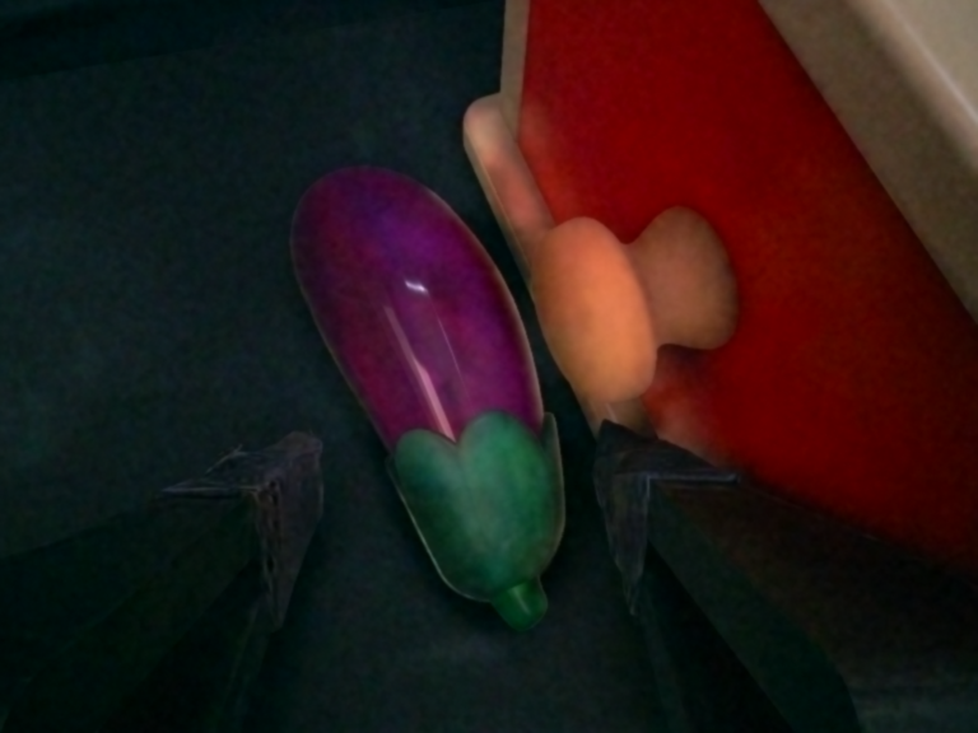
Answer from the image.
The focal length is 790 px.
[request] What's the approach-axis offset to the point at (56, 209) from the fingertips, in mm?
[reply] 55 millimeters
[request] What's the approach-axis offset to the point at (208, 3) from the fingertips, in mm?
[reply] 106 millimeters
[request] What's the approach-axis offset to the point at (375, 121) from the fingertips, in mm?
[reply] 76 millimeters
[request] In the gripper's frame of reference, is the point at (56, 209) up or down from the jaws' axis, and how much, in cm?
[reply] Up by 2.1 centimeters
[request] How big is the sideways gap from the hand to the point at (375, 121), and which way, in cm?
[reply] Left by 2.1 centimeters
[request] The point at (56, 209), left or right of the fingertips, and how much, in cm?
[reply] Left by 8.8 centimeters
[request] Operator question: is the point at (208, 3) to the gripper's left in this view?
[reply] Yes
